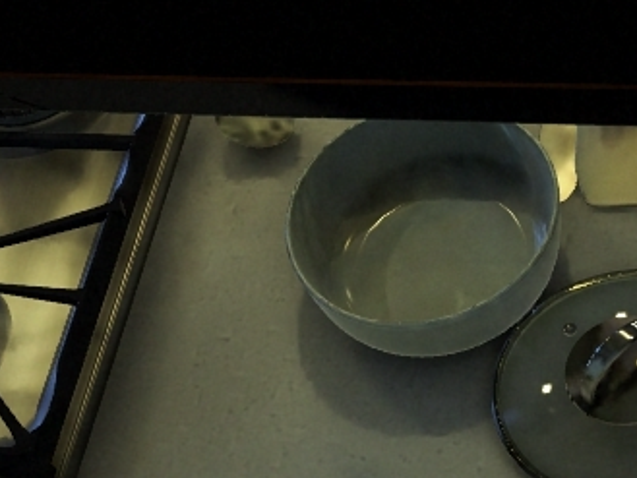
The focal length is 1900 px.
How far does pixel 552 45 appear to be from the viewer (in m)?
0.609

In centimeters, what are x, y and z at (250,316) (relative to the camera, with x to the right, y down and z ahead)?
(-4.6, 5.2, 128.3)

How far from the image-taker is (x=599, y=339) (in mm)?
1171

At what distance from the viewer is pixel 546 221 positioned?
4.090ft

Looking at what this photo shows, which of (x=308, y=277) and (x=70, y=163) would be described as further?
(x=70, y=163)

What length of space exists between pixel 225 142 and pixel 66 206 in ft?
0.449

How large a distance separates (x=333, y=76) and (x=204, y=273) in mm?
675

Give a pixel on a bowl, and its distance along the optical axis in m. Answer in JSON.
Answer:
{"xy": [424, 264], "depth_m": 1.268}

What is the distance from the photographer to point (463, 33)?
614 millimetres

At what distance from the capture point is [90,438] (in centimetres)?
125.9

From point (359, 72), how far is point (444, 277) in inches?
24.57

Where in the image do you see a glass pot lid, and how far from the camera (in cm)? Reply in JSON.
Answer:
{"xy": [583, 405], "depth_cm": 115.0}

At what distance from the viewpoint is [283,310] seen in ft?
4.198

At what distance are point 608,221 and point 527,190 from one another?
0.190 feet

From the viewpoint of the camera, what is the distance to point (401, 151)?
4.250 ft

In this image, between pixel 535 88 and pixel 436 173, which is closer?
pixel 535 88

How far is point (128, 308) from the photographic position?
4.293 ft

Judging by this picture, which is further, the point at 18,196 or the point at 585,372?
the point at 18,196

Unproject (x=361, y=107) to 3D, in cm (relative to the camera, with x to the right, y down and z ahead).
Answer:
(1.5, -4.6, 65.6)
